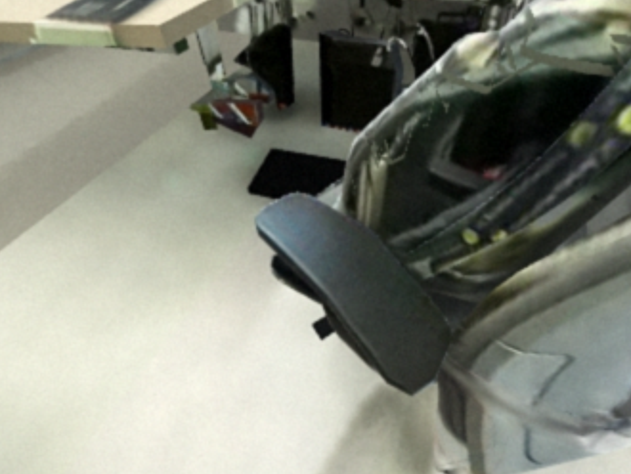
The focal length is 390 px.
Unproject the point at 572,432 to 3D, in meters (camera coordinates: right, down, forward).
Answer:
(0.250, 0.182, 0.405)

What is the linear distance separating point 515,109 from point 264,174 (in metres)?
1.234

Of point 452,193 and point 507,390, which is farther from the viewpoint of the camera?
point 507,390

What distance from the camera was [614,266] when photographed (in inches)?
8.25

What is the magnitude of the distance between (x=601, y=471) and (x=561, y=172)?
33.13 inches

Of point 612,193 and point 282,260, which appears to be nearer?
point 612,193

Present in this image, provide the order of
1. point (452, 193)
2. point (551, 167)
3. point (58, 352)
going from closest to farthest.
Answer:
1. point (551, 167)
2. point (452, 193)
3. point (58, 352)

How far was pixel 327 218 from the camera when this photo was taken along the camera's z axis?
0.487 meters

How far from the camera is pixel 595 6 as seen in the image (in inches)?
9.73

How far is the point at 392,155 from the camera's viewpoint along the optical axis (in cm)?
39.7

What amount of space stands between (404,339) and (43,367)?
1051mm

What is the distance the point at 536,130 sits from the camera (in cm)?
28.1

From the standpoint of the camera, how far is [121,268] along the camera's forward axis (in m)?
1.245

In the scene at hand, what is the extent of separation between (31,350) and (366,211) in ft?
3.496

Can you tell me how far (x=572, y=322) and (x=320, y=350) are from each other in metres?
0.796

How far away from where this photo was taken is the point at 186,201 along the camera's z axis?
1430 millimetres

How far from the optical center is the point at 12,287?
4.022 ft

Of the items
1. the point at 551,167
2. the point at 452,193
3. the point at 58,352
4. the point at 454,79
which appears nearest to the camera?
the point at 551,167

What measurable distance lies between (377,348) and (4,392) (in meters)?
1.070

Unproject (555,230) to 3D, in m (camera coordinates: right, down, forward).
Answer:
(0.230, -0.012, 0.373)

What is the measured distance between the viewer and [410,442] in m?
0.885

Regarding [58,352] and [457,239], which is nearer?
[457,239]

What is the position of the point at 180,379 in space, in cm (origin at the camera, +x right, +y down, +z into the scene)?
(-32.5, 32.9, 100.6)
